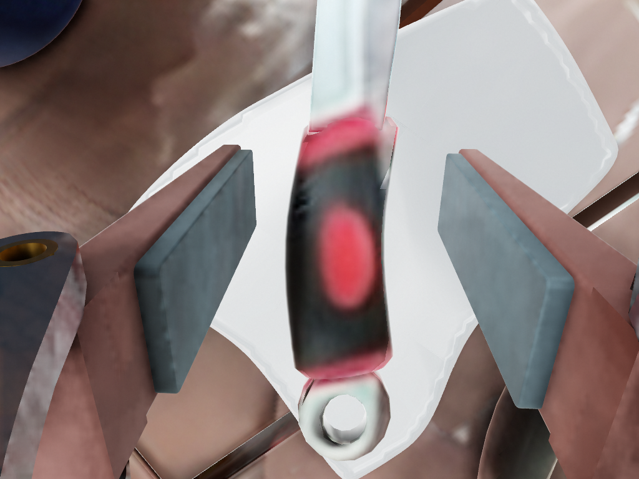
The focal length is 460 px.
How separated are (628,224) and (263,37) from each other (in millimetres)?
103

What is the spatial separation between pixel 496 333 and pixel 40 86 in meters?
0.124

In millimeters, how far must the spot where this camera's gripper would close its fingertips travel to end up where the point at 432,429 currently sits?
69

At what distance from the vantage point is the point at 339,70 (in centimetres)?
10.1

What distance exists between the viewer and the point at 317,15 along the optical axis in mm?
100

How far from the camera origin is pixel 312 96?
103 millimetres

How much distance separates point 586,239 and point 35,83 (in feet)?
0.428

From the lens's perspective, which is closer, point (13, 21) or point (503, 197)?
point (503, 197)

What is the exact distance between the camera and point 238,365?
126 mm

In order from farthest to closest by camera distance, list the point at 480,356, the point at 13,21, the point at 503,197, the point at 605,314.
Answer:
the point at 480,356 > the point at 13,21 > the point at 503,197 > the point at 605,314

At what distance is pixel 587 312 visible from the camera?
0.049 meters

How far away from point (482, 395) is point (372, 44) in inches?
3.66

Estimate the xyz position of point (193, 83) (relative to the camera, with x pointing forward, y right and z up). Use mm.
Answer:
(118, -32, 40)

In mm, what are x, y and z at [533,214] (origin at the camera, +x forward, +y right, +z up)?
(68, 31, 4)

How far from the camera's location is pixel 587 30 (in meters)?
0.112

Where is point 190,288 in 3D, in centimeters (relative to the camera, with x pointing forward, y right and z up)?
(6.5, -1.8, -0.7)

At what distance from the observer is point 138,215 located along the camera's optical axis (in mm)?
67

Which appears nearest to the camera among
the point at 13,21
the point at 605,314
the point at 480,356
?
the point at 605,314

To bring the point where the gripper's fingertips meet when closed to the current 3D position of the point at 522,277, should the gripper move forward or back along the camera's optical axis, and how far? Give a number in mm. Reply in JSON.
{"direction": "back", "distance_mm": 52}

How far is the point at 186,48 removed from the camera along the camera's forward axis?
117 mm

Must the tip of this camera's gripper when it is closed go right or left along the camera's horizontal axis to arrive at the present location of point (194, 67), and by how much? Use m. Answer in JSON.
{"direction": "left", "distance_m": 0.039}

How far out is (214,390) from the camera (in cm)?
12.7

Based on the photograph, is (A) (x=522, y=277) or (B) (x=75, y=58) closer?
(A) (x=522, y=277)

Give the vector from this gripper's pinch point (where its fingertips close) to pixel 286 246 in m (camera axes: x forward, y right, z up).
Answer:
(0.000, -0.015, -0.014)

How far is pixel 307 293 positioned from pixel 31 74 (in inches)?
3.60
